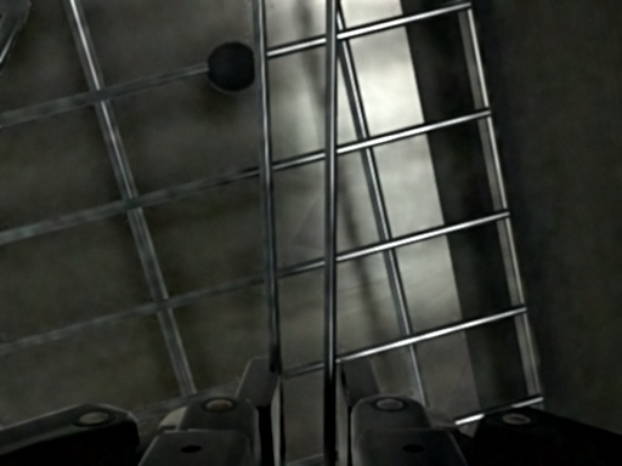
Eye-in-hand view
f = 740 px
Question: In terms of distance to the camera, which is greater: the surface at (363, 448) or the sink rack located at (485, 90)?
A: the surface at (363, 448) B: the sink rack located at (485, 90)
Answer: B

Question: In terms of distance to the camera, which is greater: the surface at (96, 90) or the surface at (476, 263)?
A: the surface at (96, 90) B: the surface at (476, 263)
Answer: B

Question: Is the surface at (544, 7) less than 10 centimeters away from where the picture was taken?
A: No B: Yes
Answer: A

